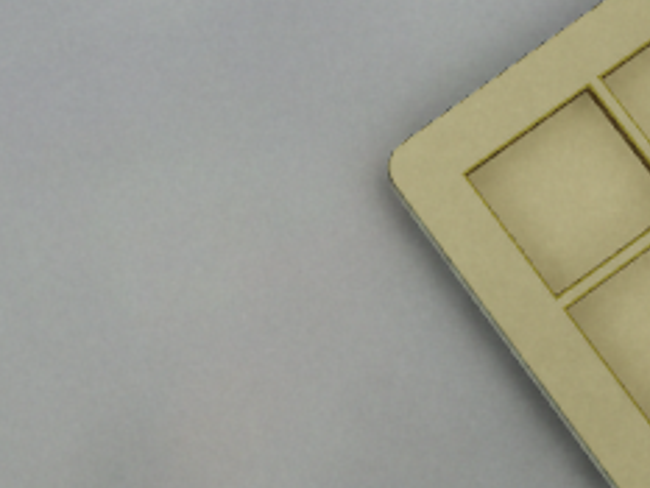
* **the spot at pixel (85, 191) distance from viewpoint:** 25.4 cm
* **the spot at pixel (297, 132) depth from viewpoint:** 25.4 cm
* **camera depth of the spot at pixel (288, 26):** 25.7 cm
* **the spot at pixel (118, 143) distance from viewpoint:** 25.5 cm
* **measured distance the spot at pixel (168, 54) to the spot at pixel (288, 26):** 2.2 cm
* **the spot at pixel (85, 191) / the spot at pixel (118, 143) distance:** 1.0 cm
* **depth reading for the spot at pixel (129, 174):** 25.4 cm
